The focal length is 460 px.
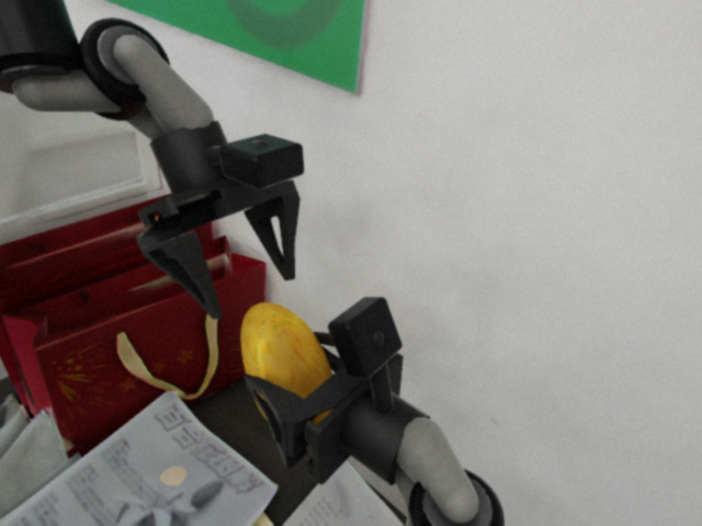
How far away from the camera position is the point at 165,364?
0.599 metres

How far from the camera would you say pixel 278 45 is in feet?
1.521

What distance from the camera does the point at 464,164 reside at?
0.385 meters

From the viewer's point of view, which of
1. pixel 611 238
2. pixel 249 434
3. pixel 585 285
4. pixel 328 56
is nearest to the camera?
pixel 611 238

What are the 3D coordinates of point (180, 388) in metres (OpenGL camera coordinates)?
(-0.232, -0.172, -0.635)

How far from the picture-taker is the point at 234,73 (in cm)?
54.0

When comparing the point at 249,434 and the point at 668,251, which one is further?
the point at 249,434

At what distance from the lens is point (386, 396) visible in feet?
1.067

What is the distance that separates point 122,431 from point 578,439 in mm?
518

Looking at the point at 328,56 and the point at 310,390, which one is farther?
the point at 328,56

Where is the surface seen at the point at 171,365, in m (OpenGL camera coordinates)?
(-0.233, -0.134, -0.607)

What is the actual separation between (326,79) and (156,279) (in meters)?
0.362

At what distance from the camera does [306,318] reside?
2.122 feet

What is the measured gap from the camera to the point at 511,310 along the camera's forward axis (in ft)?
1.349

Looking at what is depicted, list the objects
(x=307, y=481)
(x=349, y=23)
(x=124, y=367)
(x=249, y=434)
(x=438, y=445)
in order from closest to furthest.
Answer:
(x=438, y=445)
(x=349, y=23)
(x=124, y=367)
(x=307, y=481)
(x=249, y=434)

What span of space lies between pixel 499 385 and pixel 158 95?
0.395 meters

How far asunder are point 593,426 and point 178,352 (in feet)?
1.598

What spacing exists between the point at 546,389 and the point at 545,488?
0.129 meters

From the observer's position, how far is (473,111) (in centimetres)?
36.1

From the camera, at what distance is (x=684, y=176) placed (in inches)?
11.16

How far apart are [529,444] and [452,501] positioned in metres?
0.235

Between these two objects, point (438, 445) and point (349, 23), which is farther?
point (349, 23)

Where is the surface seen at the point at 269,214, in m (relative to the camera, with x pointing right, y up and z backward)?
(-0.072, 0.043, -0.409)
